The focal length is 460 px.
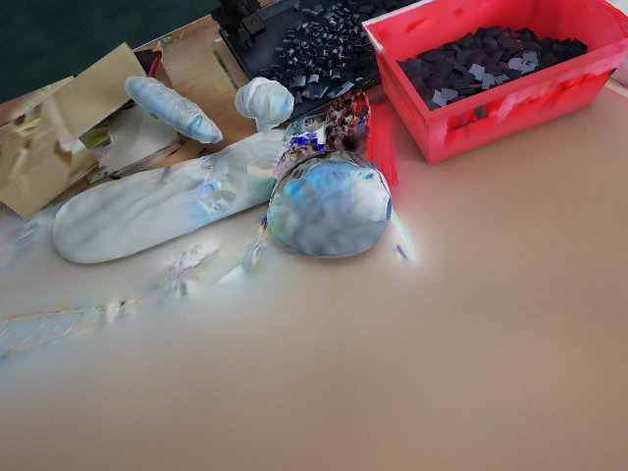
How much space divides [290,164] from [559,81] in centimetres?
49.0

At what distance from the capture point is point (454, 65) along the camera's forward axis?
870mm

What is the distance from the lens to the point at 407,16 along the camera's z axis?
868 mm

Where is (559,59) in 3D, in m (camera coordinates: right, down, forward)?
(0.452, -0.324, 0.846)

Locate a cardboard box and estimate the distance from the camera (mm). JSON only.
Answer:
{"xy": [29, 149], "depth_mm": 951}

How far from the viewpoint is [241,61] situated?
3.628 feet

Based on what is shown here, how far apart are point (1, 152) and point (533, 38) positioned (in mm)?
1117

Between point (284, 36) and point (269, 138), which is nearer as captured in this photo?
point (269, 138)

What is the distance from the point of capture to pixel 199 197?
0.881 metres

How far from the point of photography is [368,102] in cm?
95.5

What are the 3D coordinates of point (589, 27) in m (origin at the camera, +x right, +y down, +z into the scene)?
(0.494, -0.372, 0.825)

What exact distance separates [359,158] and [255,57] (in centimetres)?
44.3

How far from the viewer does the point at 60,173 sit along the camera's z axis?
97.1 cm

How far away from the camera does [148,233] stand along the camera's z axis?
86.9cm

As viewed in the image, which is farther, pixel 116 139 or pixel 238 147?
pixel 116 139

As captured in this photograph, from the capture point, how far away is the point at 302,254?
2.631 feet

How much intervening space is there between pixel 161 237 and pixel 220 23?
49.9 centimetres

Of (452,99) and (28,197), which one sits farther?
(28,197)
